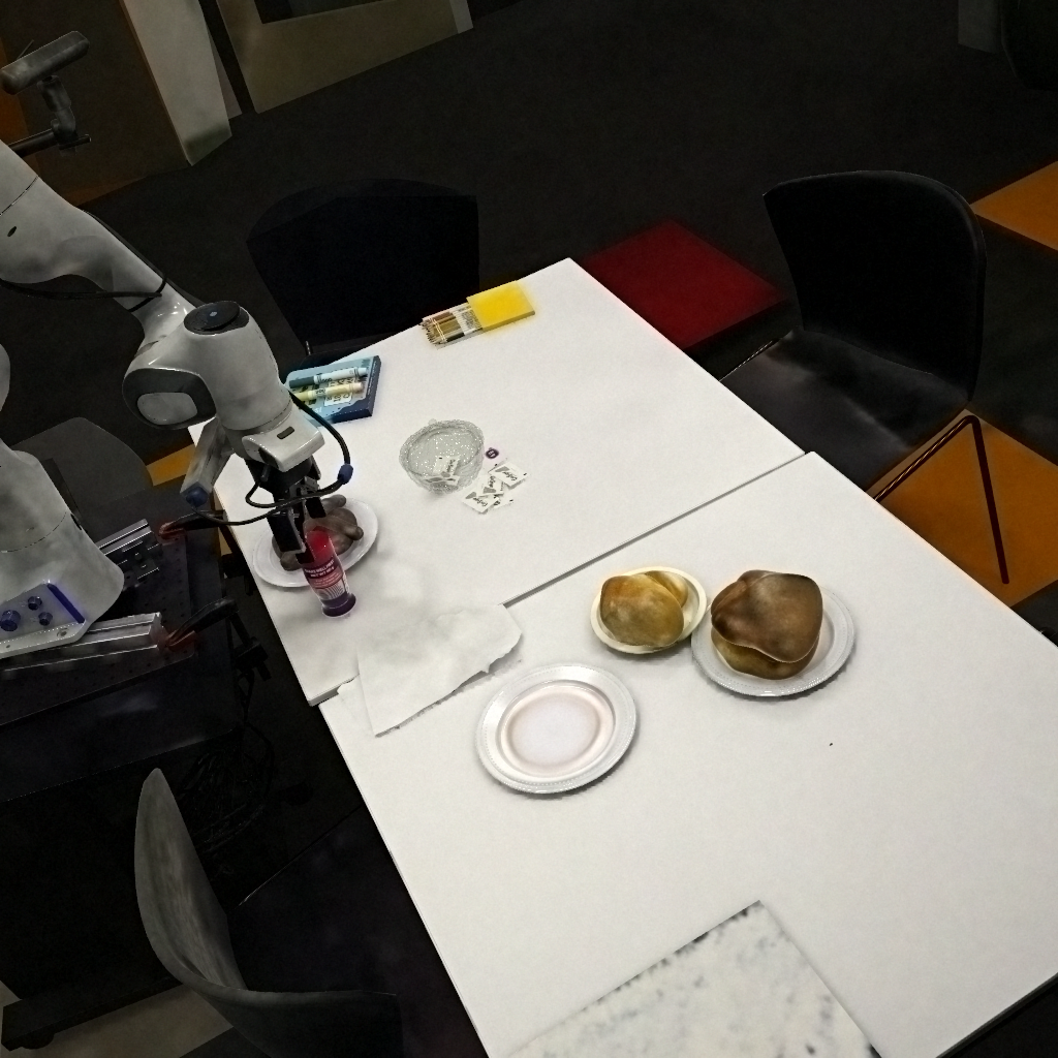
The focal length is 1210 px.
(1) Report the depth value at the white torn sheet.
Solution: 5.0 feet
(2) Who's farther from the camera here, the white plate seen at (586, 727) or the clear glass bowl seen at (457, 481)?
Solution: the clear glass bowl
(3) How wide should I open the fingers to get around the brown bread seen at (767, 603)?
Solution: 0.4 feet
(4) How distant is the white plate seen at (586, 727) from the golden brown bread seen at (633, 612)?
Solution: 0.5 feet
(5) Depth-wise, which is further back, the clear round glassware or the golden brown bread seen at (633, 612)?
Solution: the clear round glassware
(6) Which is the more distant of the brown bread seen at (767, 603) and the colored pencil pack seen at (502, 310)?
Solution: the colored pencil pack
